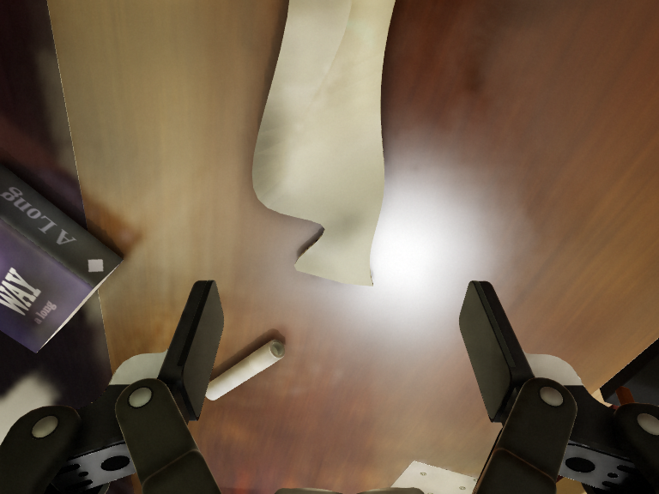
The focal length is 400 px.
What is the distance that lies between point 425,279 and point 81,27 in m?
0.20

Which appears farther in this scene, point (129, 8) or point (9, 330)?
point (9, 330)

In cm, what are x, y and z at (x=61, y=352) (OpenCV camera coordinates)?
(-22.4, 8.8, 33.8)

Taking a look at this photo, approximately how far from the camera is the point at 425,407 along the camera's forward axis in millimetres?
295

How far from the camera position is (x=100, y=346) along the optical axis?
320 mm

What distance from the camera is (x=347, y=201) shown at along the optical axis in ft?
0.64

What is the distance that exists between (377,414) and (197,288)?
0.23 meters

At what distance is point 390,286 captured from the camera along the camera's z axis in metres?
0.23

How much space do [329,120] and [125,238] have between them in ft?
0.50

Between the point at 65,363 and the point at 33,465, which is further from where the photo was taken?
the point at 65,363

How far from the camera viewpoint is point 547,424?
0.09 metres

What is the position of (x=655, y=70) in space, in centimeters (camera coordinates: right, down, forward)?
(12.0, -6.5, 14.8)

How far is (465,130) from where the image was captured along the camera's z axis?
172 mm

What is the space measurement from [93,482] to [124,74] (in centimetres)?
16.4

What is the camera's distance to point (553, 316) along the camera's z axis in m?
0.23

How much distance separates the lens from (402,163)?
0.19m

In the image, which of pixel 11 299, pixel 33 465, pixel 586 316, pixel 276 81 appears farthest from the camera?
pixel 11 299

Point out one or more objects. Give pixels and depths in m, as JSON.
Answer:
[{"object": "white marker", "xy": [245, 373], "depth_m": 0.282}, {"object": "off-white curved sheet", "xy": [301, 164], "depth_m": 0.184}]
